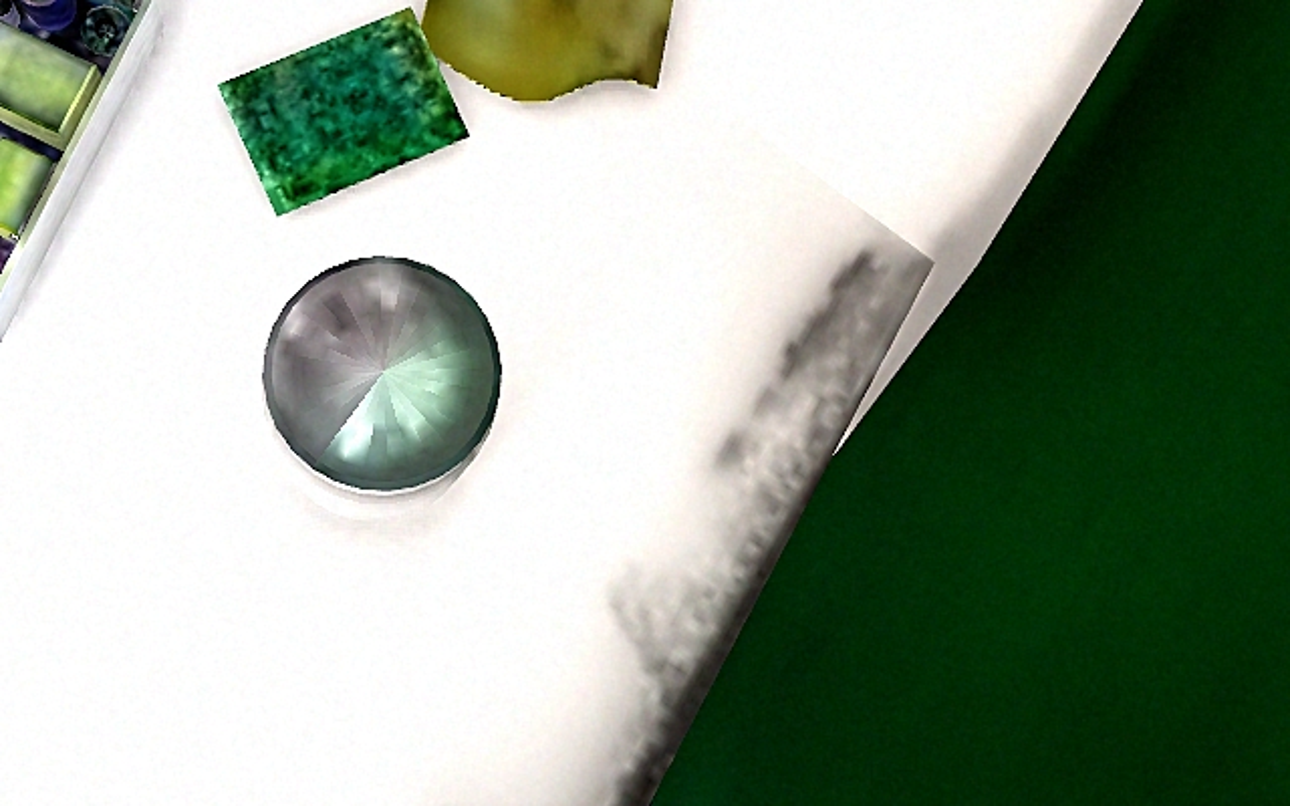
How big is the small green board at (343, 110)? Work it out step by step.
Real size ≈ 5.9 cm
Edge pixels: (247, 151), (439, 70)
Size in the image = sqrt((439 - 247)^2 + (151 - 70)^2) = 208 px
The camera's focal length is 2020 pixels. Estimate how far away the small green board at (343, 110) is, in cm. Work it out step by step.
Distance = focal length * real size / size in the image = 2020 * 5.9 / 208 = 57.3 cm
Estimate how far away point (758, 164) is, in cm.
59.0
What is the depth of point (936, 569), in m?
0.594
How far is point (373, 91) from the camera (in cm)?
56.9
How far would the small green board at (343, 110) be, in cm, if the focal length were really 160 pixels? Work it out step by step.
Distance = focal length * real size / size in the image = 160 * 5.9 / 208 = 4.5 cm
